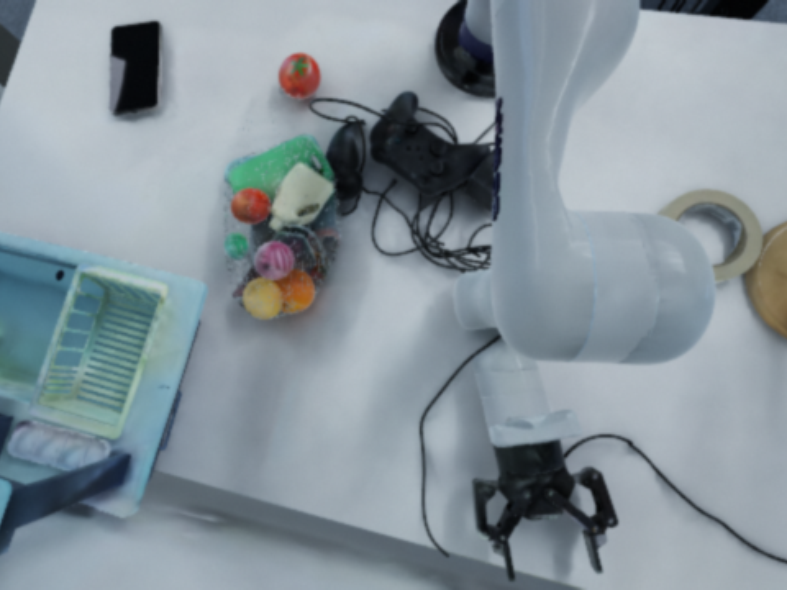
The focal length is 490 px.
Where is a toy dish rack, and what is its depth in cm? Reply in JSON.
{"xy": [63, 400], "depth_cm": 61.5}
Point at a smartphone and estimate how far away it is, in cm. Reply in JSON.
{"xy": [140, 49], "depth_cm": 76.3}
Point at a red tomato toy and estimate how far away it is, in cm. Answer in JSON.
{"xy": [307, 77], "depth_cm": 67.7}
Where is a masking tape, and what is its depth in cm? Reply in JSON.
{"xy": [738, 263], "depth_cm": 58.8}
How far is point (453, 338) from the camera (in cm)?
63.8
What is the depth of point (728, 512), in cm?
56.5
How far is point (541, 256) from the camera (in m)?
0.26
